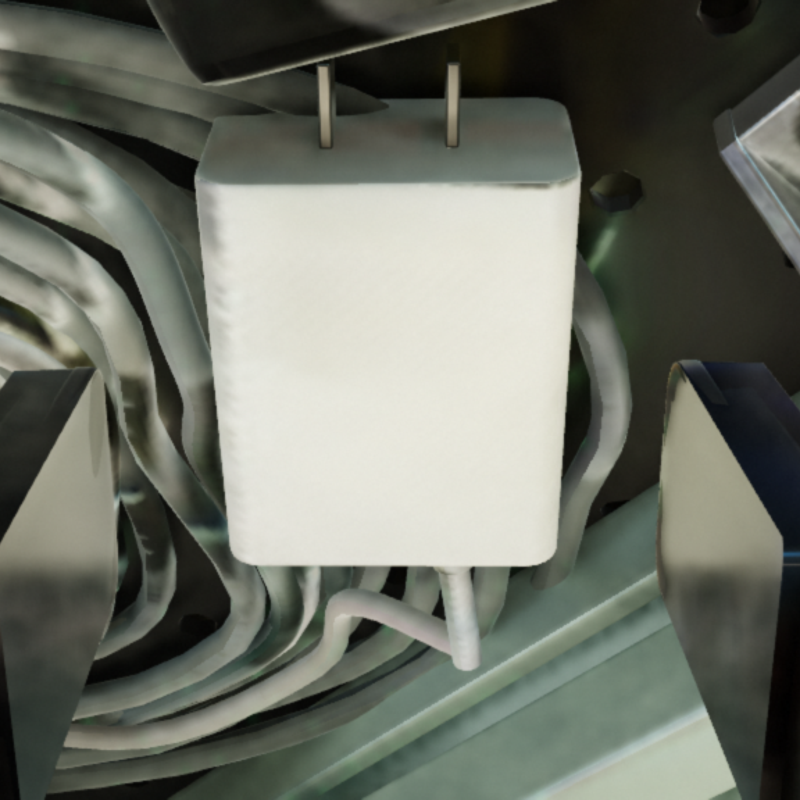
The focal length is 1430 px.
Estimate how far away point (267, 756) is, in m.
0.24
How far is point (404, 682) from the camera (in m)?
0.22
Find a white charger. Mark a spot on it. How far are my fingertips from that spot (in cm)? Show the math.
Where the fingertips would meet: at (391, 448), depth ≈ 12.8 cm
White charger: at (393, 374), depth ≈ 14.9 cm
Forward = object depth - fingertip depth = 14.9 - 12.8 = 2.1 cm
Right of the fingertips ≈ 0.0 cm
Down from the fingertips ≈ -0.7 cm
Distance = √(forward² + right² + down²) = √(2.1² + 0.0² + (-0.7)²) = 2.2 cm
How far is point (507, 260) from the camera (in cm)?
14.2
